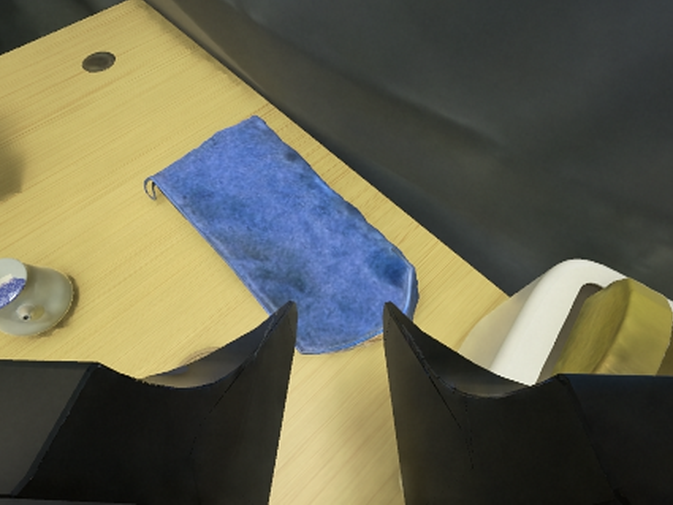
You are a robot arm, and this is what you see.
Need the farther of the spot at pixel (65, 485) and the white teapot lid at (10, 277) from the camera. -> the white teapot lid at (10, 277)
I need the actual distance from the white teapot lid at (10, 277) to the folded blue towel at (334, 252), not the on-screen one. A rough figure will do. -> about 14 in
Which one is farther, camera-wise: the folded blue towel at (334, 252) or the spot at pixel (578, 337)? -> the folded blue towel at (334, 252)
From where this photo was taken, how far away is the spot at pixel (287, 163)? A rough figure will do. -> about 19 in
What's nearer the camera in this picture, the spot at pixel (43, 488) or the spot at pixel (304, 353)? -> the spot at pixel (43, 488)
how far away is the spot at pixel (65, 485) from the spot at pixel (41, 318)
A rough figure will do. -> about 19 in
